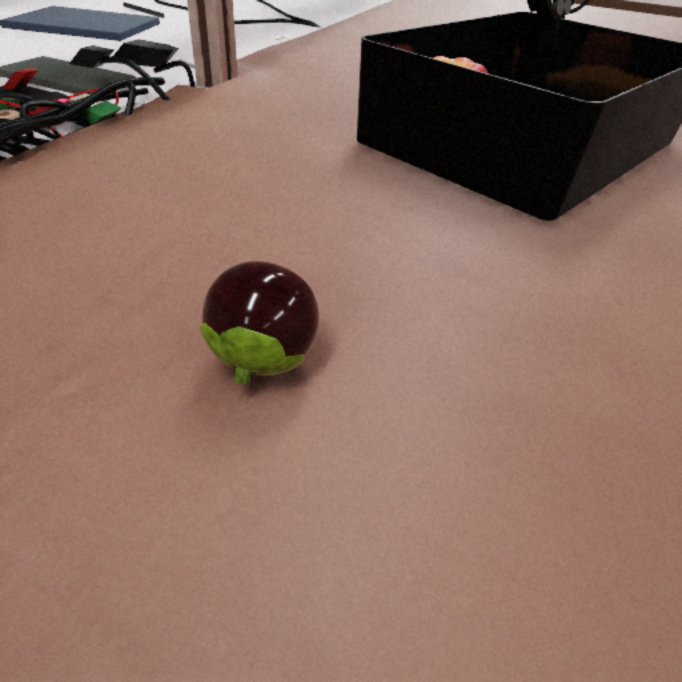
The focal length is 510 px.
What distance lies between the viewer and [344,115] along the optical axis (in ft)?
1.994

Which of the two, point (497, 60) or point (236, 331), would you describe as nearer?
point (236, 331)

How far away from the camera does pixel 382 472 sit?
0.238 meters

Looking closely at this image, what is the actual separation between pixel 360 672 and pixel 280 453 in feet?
0.316

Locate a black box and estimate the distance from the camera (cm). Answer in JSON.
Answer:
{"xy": [494, 145], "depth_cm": 42.9}

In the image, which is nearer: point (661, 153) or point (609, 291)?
point (609, 291)

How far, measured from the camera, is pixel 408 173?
492 millimetres

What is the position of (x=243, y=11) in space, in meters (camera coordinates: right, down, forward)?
(-0.208, -0.700, 1.081)

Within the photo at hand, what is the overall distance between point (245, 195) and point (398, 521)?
0.317 meters

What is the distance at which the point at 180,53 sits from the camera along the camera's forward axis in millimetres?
793

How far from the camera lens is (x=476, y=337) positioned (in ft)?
1.032

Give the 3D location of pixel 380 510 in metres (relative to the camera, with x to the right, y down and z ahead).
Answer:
(0.017, 0.074, 0.223)

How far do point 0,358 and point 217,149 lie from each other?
1.023ft

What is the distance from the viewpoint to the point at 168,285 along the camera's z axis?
1.099 feet

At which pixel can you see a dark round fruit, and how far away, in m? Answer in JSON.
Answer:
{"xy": [259, 301], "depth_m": 0.237}

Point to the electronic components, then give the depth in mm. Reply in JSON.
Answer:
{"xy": [159, 56], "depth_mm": 614}

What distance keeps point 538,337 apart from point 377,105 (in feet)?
0.989

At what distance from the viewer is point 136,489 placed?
0.223m

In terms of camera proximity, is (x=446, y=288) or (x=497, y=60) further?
(x=497, y=60)

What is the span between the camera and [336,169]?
19.25 inches
